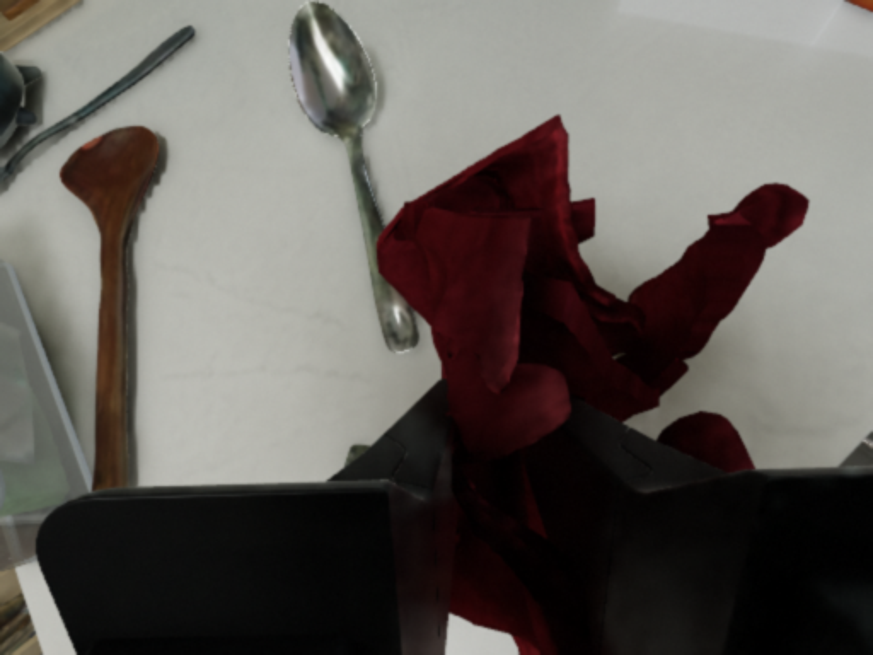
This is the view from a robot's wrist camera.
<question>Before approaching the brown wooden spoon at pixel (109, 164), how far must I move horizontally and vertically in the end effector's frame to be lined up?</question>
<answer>25.3 cm to the left, then 4.6 cm up</answer>
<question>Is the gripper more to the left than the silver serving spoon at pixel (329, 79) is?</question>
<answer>no</answer>
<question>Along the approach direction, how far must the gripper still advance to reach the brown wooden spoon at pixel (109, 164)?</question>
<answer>27.0 cm</answer>
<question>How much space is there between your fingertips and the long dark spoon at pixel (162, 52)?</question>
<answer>43.1 cm</answer>
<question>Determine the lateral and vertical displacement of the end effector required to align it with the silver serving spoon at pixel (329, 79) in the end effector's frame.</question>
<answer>8.5 cm to the left, then 10.2 cm up</answer>
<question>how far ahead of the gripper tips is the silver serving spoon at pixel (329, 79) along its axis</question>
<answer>26.5 cm</answer>
